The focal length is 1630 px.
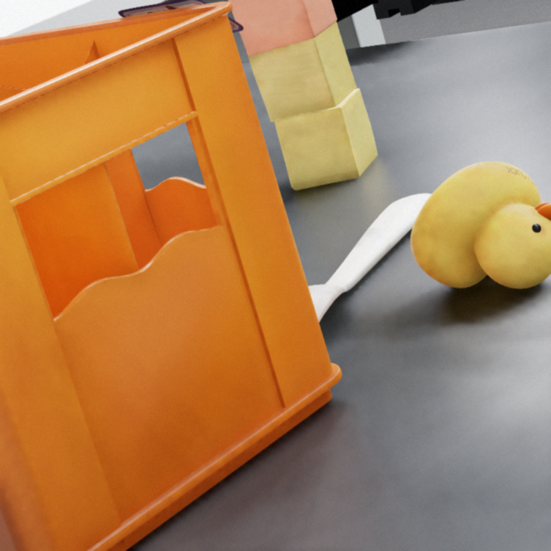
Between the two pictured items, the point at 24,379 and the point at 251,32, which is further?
the point at 251,32

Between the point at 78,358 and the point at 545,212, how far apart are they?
186 millimetres

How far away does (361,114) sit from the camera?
775 mm

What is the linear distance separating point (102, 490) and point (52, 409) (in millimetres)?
29

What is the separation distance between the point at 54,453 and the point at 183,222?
122 mm

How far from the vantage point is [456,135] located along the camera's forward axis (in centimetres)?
78.1

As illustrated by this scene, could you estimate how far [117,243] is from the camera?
17.78 inches

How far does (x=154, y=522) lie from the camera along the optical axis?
456 mm

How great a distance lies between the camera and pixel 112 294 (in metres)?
0.44

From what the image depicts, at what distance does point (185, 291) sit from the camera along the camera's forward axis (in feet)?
1.51

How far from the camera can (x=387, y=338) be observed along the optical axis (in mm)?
549

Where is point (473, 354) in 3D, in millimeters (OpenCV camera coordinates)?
(62, 25, 513)

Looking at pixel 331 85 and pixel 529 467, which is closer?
pixel 529 467

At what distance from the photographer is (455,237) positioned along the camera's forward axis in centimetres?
55.3

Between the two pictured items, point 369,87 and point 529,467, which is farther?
point 369,87

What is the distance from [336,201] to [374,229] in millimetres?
82

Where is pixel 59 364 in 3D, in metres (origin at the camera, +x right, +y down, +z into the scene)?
(-0.057, 0.023, 0.427)
